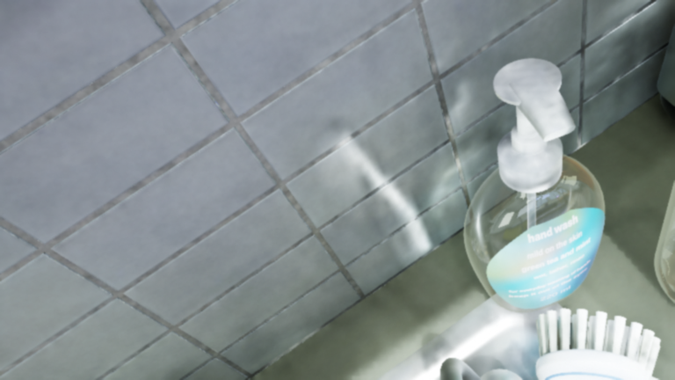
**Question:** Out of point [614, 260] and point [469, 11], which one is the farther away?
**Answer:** Point [614, 260]

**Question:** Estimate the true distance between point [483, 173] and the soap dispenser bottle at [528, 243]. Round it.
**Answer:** Around 0.10 m

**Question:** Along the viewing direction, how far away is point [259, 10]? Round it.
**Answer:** Around 0.20 m

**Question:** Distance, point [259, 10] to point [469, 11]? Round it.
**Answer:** Around 0.11 m

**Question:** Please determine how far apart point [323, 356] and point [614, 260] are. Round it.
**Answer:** Around 0.20 m

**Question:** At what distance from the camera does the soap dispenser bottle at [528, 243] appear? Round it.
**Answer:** Around 0.25 m

